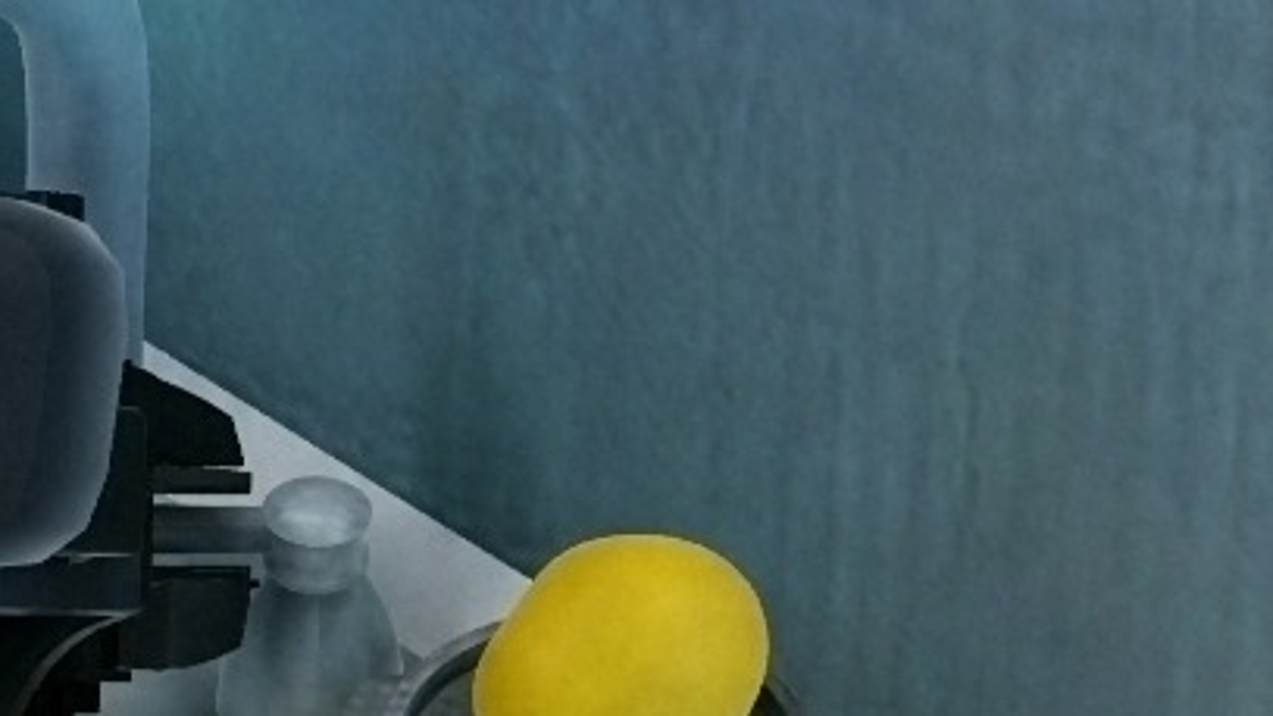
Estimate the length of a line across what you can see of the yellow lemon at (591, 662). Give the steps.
Physical size ≈ 4.2 cm
Endpoints: (478, 662), (765, 662)
Size in pixels = 765 - 478 = 287 px
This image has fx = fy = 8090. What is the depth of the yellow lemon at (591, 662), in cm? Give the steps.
Distance from the camera = focal length * physical size / size in pixels = 8090 * 4.2 / 287 = 118.4 cm
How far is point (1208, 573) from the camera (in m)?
1.201
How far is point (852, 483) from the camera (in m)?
1.247
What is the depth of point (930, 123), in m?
1.196
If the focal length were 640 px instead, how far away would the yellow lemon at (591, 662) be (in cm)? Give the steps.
Distance from the camera = focal length * physical size / size in pixels = 640 * 4.2 / 287 = 9.4 cm
